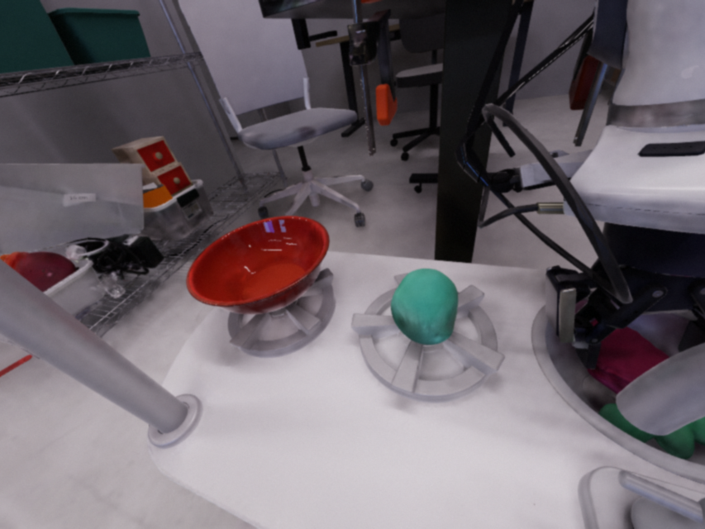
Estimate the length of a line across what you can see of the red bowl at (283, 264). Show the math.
True size ≈ 14.7 cm
Edge pixels: (188, 291), (328, 244)
Size in the image = √((328 - 188)² + (291 - 244)²) = 148 px
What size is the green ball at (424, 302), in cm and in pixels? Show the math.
True size ≈ 6.4 cm
Edge pixels: (416, 342), (432, 268)
Size in the image = √((432 - 416)² + (342 - 268)²) = 76 px
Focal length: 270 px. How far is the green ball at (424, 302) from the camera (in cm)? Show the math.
Distance = focal length × true size / size in the image = 270 × 6.4 / 76 = 22.7 cm
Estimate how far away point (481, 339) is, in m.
0.25
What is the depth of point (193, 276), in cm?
28.8
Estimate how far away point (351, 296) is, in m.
0.33
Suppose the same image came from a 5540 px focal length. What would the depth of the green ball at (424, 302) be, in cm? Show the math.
Distance = focal length × true size / size in the image = 5540 × 6.4 / 76 = 466.5 cm
